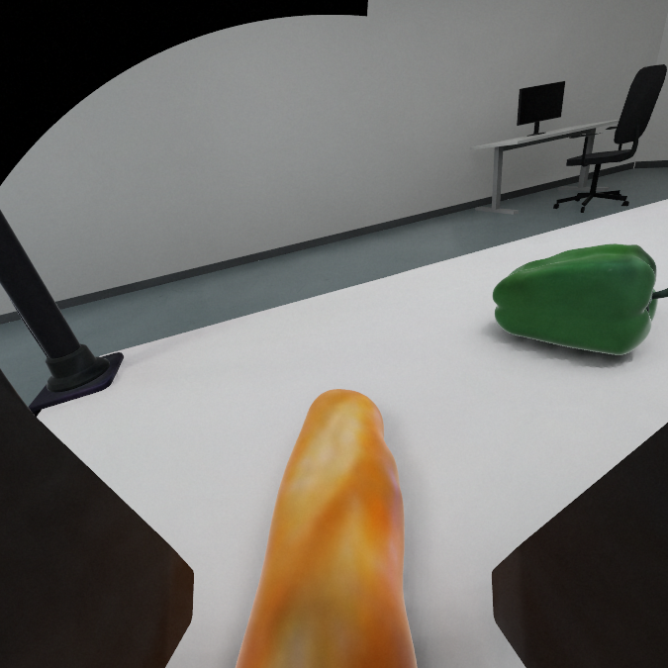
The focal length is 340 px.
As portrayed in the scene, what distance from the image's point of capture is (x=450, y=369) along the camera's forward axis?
0.829 ft

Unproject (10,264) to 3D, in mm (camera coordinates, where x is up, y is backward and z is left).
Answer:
(55, -277, 262)

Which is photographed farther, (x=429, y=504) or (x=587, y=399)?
(x=587, y=399)

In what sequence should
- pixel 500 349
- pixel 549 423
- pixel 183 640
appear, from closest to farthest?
pixel 183 640 → pixel 549 423 → pixel 500 349

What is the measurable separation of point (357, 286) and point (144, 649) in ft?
1.339

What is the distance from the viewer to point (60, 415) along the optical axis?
287mm

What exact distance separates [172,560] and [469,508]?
13.2 centimetres

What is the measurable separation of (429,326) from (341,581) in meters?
0.245

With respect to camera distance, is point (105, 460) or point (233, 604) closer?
point (233, 604)

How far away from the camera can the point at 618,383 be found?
0.694 ft

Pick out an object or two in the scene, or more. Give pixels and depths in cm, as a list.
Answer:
- orange brown baguette (314, 622): 9.4 cm
- green bell pepper (554, 305): 22.9 cm

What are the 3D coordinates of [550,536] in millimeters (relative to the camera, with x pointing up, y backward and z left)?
(-38, -63, -40)

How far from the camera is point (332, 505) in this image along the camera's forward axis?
127 mm

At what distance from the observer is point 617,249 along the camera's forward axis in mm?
227

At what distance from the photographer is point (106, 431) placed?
0.255 metres

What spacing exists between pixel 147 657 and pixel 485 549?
0.416 feet

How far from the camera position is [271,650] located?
9.0 centimetres

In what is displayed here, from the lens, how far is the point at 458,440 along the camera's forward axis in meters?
0.192
